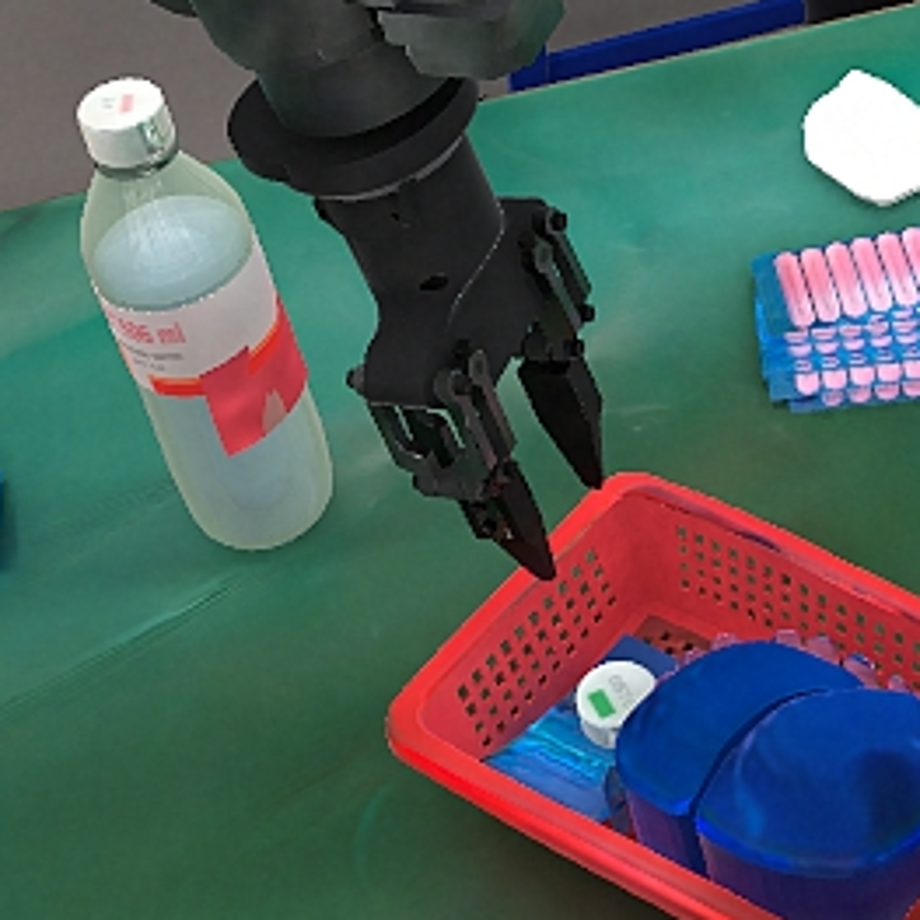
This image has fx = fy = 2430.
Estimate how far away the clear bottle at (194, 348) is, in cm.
95.5
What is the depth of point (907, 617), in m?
0.893
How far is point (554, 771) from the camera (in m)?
0.912
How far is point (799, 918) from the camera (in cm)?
84.5
